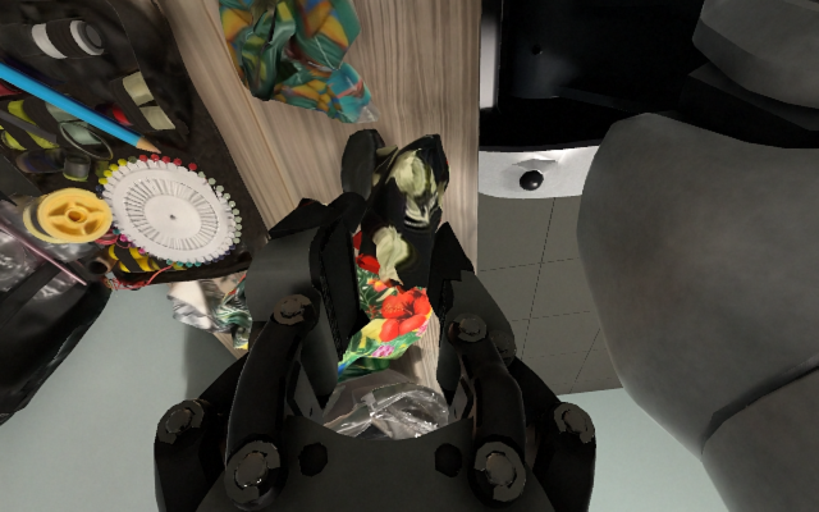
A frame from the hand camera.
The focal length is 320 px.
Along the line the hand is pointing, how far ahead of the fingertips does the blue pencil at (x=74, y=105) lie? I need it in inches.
3.2 in

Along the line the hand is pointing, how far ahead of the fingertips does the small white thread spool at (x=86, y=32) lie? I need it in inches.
3.6 in

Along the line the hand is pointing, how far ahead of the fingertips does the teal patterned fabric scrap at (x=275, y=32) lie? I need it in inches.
3.4 in

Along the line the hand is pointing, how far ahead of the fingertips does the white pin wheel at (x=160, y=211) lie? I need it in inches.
2.9 in

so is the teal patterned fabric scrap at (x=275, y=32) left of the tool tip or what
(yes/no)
Yes

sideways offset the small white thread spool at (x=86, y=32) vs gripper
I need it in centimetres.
Left by 15.4 cm

